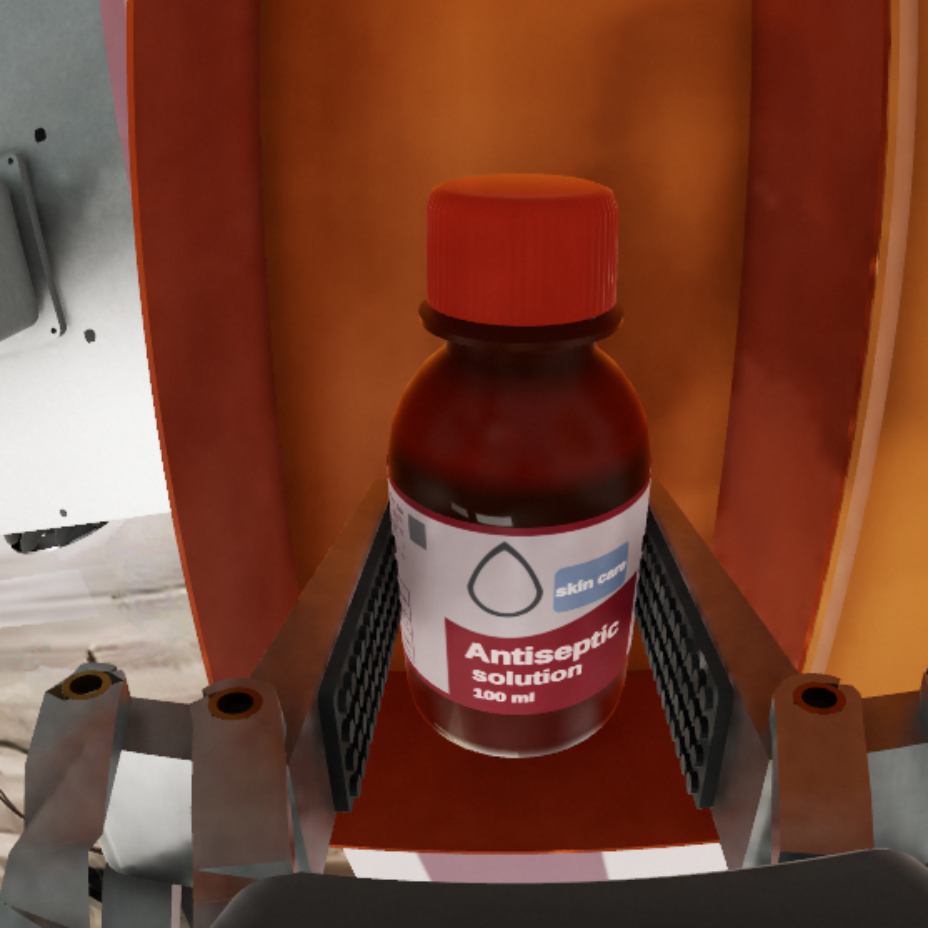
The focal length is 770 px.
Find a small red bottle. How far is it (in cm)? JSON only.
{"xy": [477, 517], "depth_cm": 11.5}
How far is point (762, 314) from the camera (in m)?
0.165
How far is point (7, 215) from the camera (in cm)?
56.7
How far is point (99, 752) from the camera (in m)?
0.064
